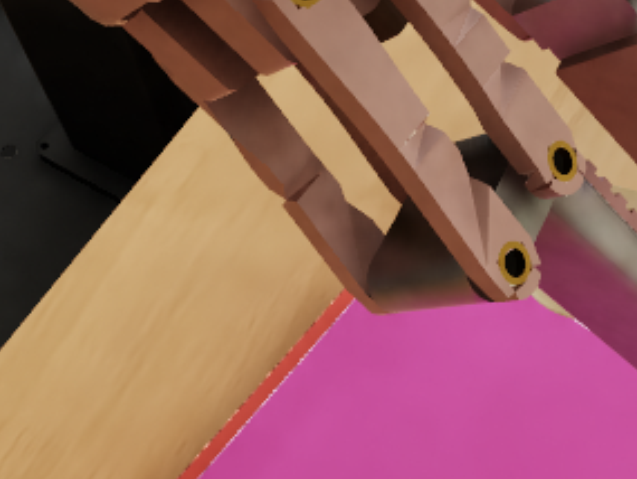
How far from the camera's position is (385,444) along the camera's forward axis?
28.4cm

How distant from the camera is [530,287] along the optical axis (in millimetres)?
151

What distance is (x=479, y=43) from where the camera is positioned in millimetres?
151

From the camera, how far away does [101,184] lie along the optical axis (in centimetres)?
85.3

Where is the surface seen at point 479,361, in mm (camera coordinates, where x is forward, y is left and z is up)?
(293, -42, -32)

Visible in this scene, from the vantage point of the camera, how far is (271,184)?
165 millimetres

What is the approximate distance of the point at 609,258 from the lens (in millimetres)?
169

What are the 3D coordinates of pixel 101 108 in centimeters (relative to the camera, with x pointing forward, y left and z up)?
(76.7, 14.8, 9.0)

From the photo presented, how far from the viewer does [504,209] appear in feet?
0.491

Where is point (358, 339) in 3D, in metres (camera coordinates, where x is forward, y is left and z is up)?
(0.299, -0.011, -0.027)

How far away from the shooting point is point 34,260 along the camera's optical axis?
0.840 m

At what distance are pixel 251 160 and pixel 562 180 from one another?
45mm

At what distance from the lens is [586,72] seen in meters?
0.192
